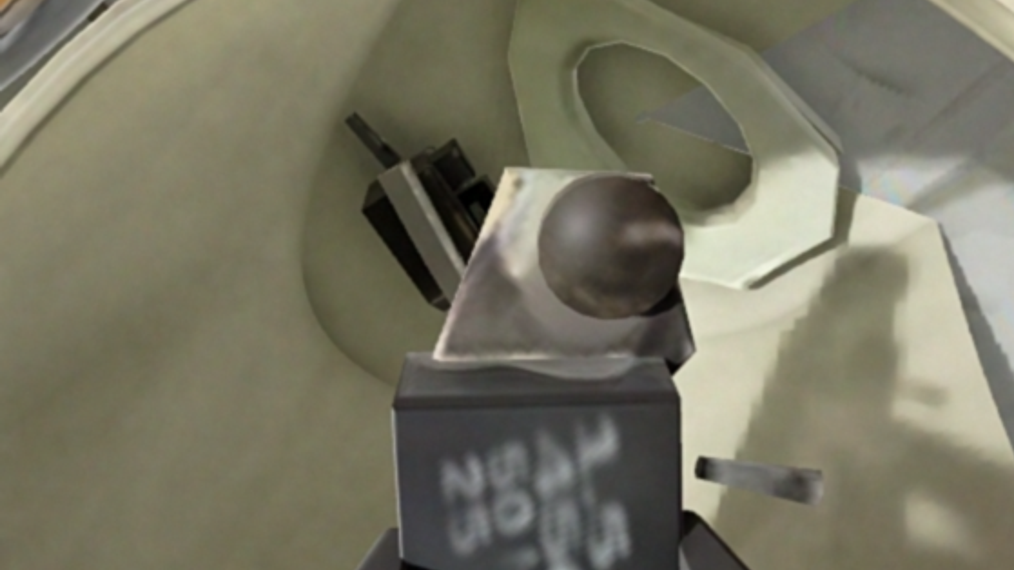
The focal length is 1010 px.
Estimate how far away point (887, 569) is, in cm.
17.7
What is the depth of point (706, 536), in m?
0.097
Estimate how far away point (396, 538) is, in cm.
9.9
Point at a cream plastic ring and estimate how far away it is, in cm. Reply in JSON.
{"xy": [770, 124], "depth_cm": 23.6}
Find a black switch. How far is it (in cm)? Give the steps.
Position in the image: (432, 195)
Edges: (375, 229), (469, 161)
Apparent span = √((469 − 375)² + (229 − 161)²) = 116 px
Real span ≈ 2.7 cm
Distance = focal length × real span ÷ apparent span = 1010 × 2.7 ÷ 116 = 23.5 cm
